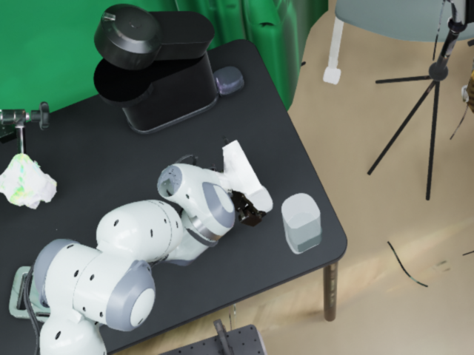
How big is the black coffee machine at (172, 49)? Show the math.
Actual span ≈ 32.4 cm
Edge pixels: (98, 93), (213, 26)
Apparent span = √((213 − 98)² + (93 − 26)²) = 133 px
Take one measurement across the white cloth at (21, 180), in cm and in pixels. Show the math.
Actual span ≈ 13.2 cm
Edge pixels: (6, 169), (50, 201)
Apparent span = √((50 − 6)² + (201 − 169)²) = 54 px
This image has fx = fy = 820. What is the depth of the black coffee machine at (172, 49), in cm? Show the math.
Distance = focal length × actual span / apparent span = 820 × 32.4 / 133 = 199.8 cm
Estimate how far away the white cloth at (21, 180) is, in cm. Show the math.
Distance = focal length × actual span / apparent span = 820 × 13.2 / 54 = 200.4 cm
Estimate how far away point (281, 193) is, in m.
2.109
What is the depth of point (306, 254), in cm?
204.0
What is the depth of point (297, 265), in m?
2.030
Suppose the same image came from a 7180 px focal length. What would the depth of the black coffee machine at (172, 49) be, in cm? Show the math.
Distance = focal length × actual span / apparent span = 7180 × 32.4 / 133 = 1749.1 cm
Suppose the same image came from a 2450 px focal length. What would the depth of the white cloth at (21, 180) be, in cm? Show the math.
Distance = focal length × actual span / apparent span = 2450 × 13.2 / 54 = 598.9 cm
